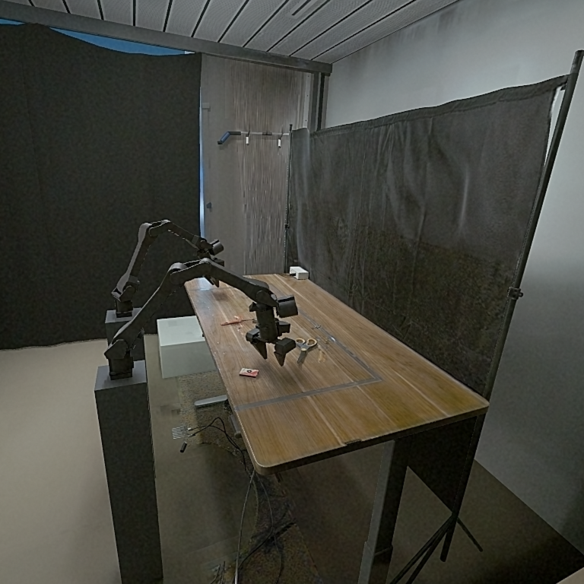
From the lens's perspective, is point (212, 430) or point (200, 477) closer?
point (200, 477)

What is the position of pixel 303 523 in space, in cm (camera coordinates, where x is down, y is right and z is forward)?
(104.6, 5.0, 160.5)

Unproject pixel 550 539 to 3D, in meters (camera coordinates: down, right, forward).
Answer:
(1.114, 1.162, 1.599)

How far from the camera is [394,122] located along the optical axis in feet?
4.693

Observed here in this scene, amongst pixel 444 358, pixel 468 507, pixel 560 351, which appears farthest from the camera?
pixel 468 507

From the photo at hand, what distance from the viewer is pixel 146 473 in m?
1.184

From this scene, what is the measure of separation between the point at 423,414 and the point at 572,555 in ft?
4.163

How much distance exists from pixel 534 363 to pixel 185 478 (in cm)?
179.5

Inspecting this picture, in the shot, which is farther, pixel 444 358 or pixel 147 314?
pixel 444 358

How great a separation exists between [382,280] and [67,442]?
1921 millimetres

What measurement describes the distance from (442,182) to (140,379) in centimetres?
121.8

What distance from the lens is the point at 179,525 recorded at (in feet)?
5.137

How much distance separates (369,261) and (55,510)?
1.805 meters

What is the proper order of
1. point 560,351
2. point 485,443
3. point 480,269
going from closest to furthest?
point 480,269 → point 560,351 → point 485,443

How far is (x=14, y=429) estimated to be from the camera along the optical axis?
2.057 meters

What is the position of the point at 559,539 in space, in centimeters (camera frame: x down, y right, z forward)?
(111.6, 120.5, 160.1)

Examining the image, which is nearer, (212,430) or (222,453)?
(222,453)

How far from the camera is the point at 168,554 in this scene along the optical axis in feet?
4.738

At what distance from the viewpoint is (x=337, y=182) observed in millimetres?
1832

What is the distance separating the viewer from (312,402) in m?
1.028

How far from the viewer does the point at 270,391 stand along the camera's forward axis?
106.6 centimetres

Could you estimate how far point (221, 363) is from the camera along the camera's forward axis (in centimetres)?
120.3

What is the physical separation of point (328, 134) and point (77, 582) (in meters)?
2.208
